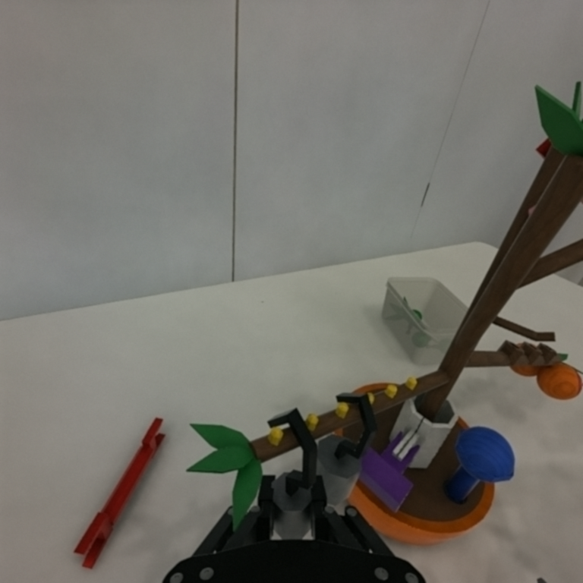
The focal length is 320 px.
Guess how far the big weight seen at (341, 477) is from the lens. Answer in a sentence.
The big weight seen at (341, 477) is at a depth of 0.180 m.
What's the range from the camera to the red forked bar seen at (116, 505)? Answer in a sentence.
The red forked bar seen at (116, 505) appears at a camera distance of 0.226 m.
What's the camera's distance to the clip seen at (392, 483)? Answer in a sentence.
The distance between the lens and the clip seen at (392, 483) is 0.205 m.
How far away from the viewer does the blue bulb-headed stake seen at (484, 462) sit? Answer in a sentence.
The distance from the camera to the blue bulb-headed stake seen at (484, 462) is 0.201 m.
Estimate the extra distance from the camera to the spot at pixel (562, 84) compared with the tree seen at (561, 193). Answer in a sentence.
The additional distance from the camera to the spot at pixel (562, 84), beyond the tree seen at (561, 193), is 0.559 m.
